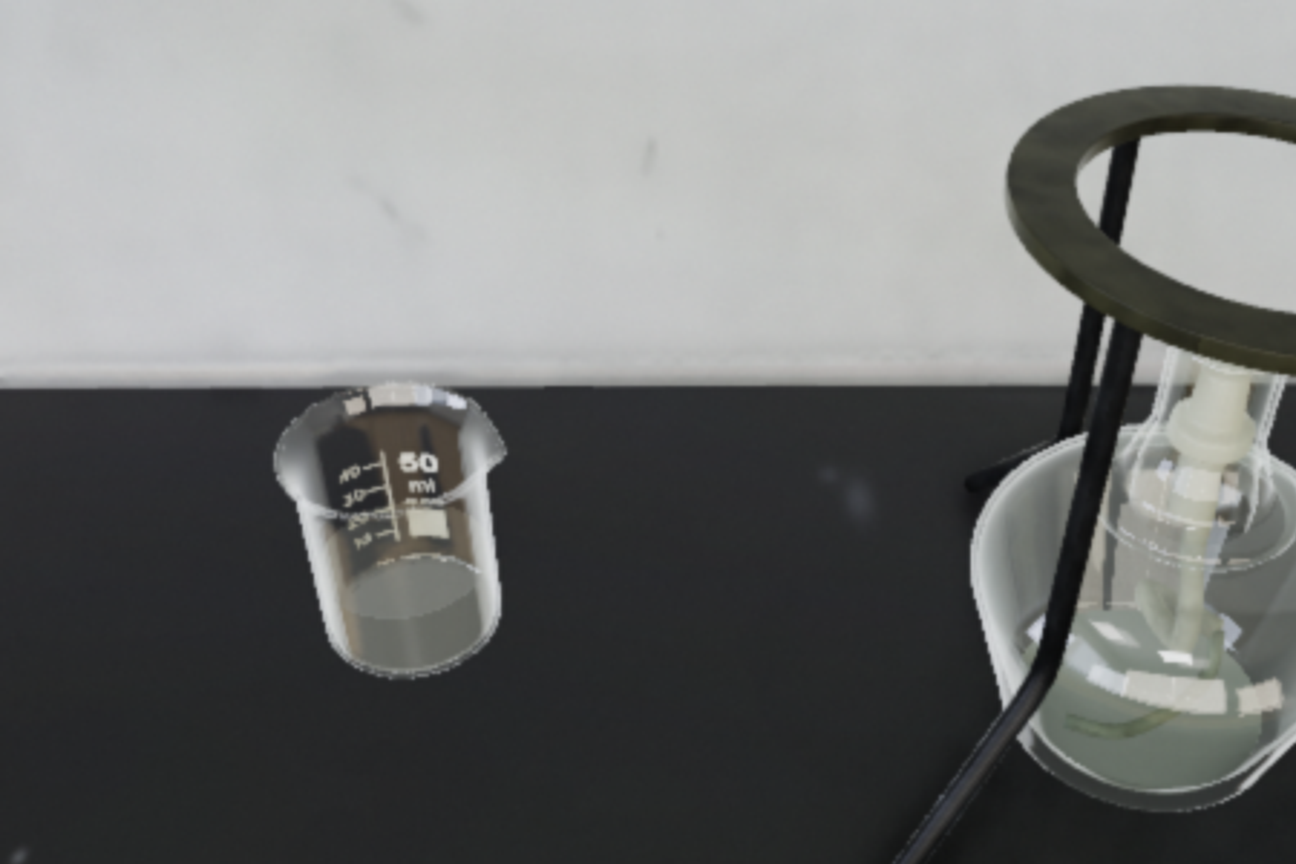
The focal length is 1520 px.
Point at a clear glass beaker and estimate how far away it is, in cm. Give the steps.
Pixel: (404, 468)
Edge pixels: (365, 386), (456, 664)
Size in pixels = sqrt((456 - 365)^2 + (664 - 386)^2) = 293 px
Actual size: about 7.5 cm
Depth = focal length * actual size / size in pixels = 1520 * 7.5 / 293 = 38.9 cm
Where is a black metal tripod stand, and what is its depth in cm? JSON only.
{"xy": [1090, 266], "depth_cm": 27.7}
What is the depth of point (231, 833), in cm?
35.3
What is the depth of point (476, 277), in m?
0.482
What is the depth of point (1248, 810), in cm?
36.1
